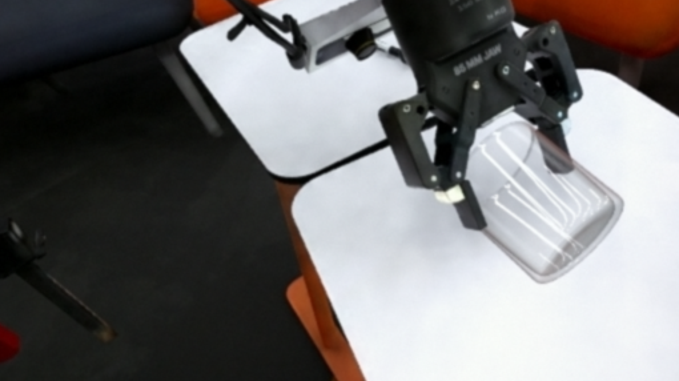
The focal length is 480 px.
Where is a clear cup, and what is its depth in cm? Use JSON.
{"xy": [569, 219], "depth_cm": 29.5}
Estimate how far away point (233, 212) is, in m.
1.39
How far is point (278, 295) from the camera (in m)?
1.17
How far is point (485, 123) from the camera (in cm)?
32.6
